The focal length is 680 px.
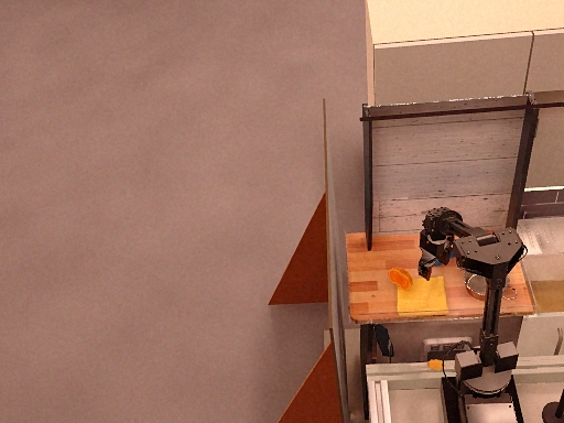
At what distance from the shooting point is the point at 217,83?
10.254 feet

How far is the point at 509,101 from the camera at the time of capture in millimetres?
1371

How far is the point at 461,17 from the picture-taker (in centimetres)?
197.6

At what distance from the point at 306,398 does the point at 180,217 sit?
1.067m

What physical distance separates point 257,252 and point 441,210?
1.121 metres

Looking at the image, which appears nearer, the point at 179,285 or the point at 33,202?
the point at 179,285

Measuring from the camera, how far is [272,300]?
217.9 cm

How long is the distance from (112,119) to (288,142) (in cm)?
82.1

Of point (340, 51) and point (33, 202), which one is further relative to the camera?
point (340, 51)

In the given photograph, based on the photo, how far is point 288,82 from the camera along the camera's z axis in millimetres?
3068

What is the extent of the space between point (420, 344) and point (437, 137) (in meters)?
0.491

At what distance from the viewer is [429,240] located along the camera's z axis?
1.397 meters

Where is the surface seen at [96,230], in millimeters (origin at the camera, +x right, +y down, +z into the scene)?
(-688, 71, 2530)

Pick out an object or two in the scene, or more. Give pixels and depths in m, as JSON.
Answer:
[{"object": "orange food", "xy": [399, 277], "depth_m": 1.516}]

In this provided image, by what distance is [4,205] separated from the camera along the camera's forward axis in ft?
8.823

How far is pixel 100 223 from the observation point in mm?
2556

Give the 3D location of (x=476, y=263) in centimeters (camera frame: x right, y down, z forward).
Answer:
(31.0, 8.3, 108.9)

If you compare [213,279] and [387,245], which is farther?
[213,279]
